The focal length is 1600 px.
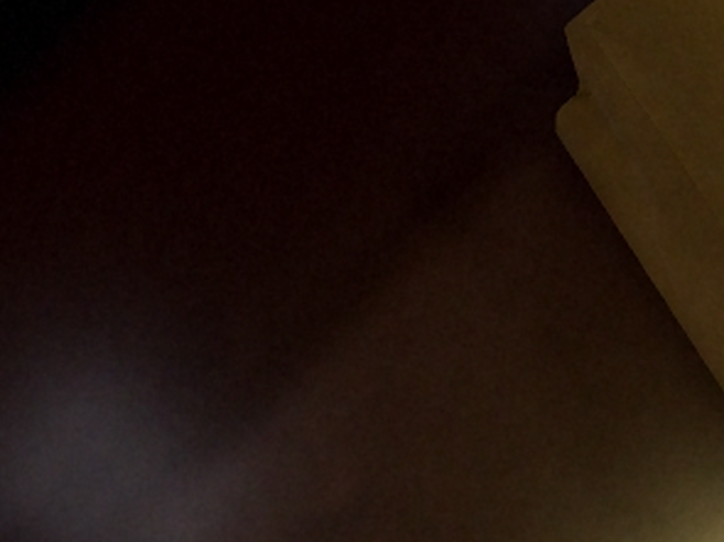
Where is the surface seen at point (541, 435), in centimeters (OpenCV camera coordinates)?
(4.8, 4.4, 43.0)

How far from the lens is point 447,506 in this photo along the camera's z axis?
1.404 feet

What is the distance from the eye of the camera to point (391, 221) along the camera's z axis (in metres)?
0.446

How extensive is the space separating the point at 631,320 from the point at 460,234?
5.3cm

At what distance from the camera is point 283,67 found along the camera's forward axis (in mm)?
458

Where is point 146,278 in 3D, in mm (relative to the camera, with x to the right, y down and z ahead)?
(-59, 2, 448)

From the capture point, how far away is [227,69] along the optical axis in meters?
0.459

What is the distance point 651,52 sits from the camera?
314 millimetres

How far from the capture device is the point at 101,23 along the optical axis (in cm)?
46.5

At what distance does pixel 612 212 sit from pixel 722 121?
133 millimetres

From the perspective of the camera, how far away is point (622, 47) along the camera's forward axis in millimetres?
330

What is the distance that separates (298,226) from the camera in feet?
1.469

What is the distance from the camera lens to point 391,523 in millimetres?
428

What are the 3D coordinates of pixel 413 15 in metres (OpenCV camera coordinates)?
(0.015, -0.072, 0.459)

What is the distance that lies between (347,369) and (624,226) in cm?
8.5
